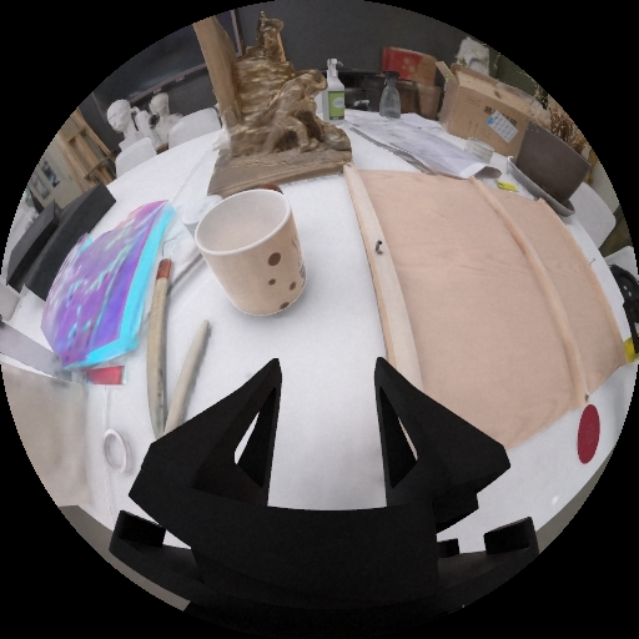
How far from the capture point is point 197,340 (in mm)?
201

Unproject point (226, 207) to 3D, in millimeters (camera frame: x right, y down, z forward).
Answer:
(-87, -105, 177)

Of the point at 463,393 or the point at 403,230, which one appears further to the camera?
the point at 403,230

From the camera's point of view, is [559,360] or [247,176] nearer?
[559,360]

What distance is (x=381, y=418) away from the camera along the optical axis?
94 millimetres

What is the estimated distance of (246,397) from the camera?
7.0 cm

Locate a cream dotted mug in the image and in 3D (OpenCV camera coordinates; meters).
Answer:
(272, 261), at (-0.035, -0.043, 0.160)

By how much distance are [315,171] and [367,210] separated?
14.9cm

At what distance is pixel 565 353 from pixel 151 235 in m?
0.648

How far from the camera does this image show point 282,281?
184 mm

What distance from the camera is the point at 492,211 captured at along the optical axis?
0.285 meters

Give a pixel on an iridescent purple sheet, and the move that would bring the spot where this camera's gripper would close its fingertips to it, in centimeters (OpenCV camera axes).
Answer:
(81, 332), offset (-35.7, -0.5, 8.0)

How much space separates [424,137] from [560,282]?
0.477 metres

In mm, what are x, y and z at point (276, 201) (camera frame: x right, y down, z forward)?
(-38, -105, 177)

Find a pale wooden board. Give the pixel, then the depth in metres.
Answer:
(499, 282), 0.219 metres

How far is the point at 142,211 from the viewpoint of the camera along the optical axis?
303 millimetres

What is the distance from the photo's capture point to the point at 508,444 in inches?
5.46

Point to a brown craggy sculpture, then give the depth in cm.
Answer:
(282,115), 26.2 cm

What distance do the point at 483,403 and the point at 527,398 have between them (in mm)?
69

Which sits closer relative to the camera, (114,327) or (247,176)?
(114,327)

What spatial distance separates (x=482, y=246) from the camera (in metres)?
0.246
